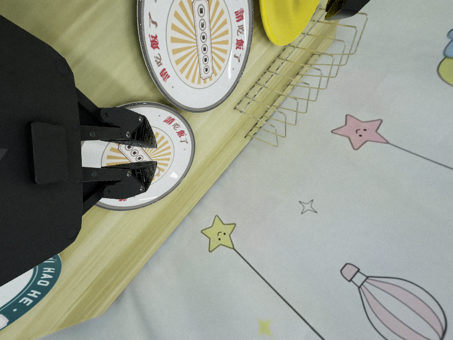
wrist cam up-down from the gripper axis to the surface at (275, 96) (cm; use signs: + is up):
15.4
lateral correction for the surface at (259, 104):
right
shift to point the gripper at the surface at (104, 215) (cm; count right and up as positive):
[-10.8, -10.0]
the surface at (104, 215) depth along approach from the gripper tips (cm):
4.3
